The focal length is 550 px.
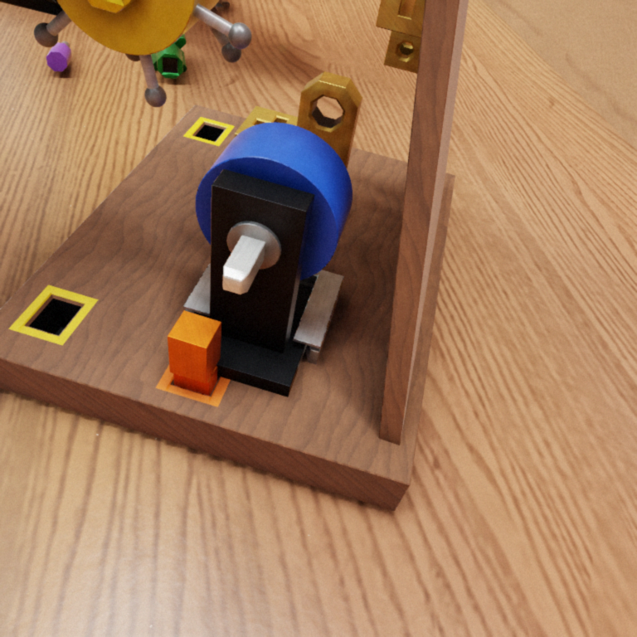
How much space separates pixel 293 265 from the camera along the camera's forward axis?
179mm

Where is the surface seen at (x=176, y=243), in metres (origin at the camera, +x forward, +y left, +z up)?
(0.256, 0.066, 0.035)

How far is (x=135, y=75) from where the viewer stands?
41.1 centimetres

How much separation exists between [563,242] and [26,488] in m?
0.319

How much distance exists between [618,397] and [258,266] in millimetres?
196

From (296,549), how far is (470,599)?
63mm

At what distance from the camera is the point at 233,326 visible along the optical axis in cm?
20.8

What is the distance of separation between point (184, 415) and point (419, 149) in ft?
0.391

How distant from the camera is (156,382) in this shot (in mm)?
203

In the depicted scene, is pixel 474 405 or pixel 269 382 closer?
pixel 269 382

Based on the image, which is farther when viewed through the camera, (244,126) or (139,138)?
(139,138)

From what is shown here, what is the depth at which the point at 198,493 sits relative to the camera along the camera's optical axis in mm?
202

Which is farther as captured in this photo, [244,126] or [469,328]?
[244,126]

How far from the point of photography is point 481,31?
599mm

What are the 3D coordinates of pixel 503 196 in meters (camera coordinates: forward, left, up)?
(0.375, -0.125, 0.083)

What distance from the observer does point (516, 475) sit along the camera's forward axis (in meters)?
0.228

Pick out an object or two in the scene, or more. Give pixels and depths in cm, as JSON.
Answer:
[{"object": "yellow cylinder", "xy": [160, 19], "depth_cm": 16.0}, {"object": "orange block", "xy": [196, 349], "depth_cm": 18.2}, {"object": "black upright block", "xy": [265, 188], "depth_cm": 16.8}]

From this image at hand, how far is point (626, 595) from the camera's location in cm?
20.1
